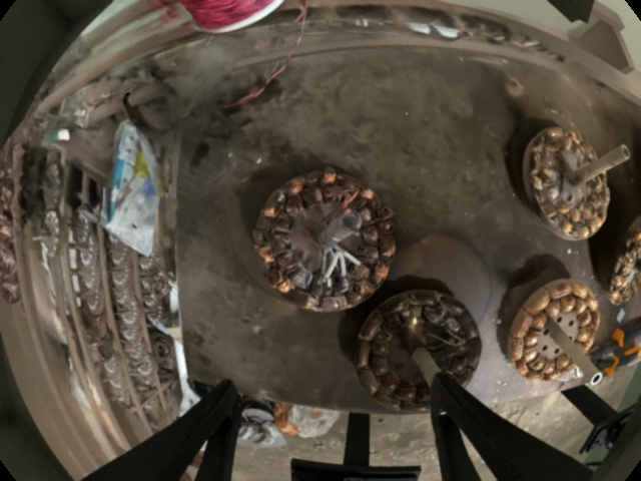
The TCP must translate sideways to align with the copper wound stator at (x=562, y=305), by 0.282 meters right.
In camera coordinates, the stator at (x=338, y=263) has a depth of 0.262 meters.
Relative to the jaws, the side-to-side position of the stator at (x=338, y=263) is 0.008 meters right.
From where the picture was taken, the copper wound stator at (x=562, y=305) is about 0.221 meters away.
Measured from the fingertips, the spot at pixel (x=266, y=83) is 0.334 meters away.
With respect to the gripper tips, the lateral displacement of the spot at pixel (x=326, y=225) is 0.004 meters left.
Measured at the fingertips, my distance to the spot at pixel (x=323, y=215) is 0.194 meters.
